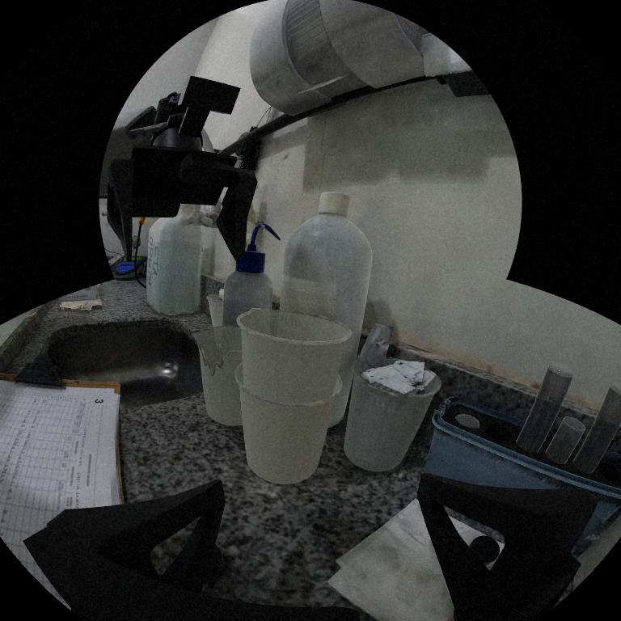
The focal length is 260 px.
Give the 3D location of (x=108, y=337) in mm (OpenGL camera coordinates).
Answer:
(-483, -65, -504)

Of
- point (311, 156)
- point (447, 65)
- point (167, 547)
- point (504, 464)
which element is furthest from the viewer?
point (311, 156)

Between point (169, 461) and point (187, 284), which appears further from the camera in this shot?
point (187, 284)

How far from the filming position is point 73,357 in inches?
17.06

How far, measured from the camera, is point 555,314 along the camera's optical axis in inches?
6.52

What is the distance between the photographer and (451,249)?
241 millimetres

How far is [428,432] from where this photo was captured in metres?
0.241

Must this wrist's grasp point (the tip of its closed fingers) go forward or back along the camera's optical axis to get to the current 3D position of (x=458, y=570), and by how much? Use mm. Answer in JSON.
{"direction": "back", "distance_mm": 46}

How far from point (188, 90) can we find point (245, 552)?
1.054ft

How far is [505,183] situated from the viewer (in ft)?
0.618

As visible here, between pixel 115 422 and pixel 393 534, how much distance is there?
0.890ft

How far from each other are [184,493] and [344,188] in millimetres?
368

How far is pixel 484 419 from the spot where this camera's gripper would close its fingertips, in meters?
0.170

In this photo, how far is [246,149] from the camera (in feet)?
1.574

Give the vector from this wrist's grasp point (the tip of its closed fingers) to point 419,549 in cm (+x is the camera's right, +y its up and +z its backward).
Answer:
(7.1, -8.6, -2.4)

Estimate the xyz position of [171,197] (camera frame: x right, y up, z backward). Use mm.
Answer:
(-133, 108, -214)

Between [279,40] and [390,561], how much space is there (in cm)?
55.3

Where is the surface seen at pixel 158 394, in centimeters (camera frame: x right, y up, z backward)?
(-34.8, -19.4, -51.8)

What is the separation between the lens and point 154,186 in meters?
0.205

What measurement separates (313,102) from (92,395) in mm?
490

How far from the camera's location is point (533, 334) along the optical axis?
0.182m

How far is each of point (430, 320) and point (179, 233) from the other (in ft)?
1.875

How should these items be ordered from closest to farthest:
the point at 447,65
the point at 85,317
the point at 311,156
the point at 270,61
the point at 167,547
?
the point at 167,547 → the point at 447,65 → the point at 270,61 → the point at 311,156 → the point at 85,317

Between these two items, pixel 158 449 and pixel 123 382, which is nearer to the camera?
pixel 158 449

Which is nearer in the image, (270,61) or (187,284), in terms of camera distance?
(270,61)

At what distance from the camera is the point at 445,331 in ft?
0.824

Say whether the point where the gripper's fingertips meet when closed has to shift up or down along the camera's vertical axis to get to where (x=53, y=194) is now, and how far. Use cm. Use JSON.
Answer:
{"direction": "up", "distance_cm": 8.9}
